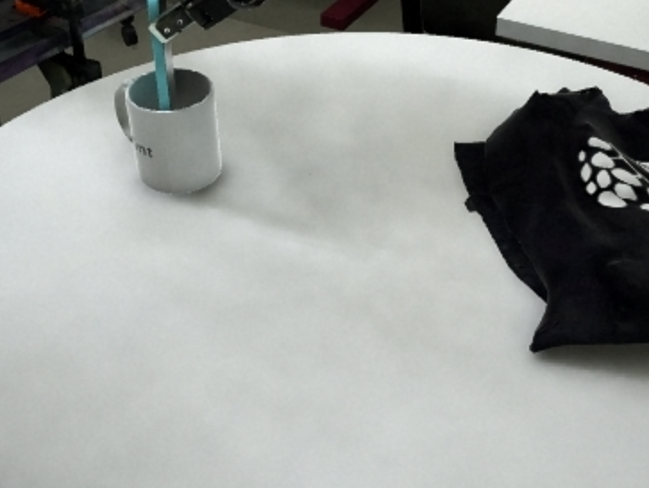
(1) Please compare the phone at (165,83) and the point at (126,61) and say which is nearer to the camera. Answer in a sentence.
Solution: Of the phone at (165,83) and the point at (126,61), the camera is closer to the phone at (165,83).
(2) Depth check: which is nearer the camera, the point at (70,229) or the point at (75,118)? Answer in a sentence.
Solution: In this photo, of the point at (70,229) and the point at (75,118), the one closer to the camera is the point at (70,229).
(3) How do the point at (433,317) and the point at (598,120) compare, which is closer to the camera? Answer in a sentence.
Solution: In this photo, of the point at (433,317) and the point at (598,120), the one closer to the camera is the point at (433,317).
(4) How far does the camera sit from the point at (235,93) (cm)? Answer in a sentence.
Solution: The range from the camera to the point at (235,93) is 118.1 cm.
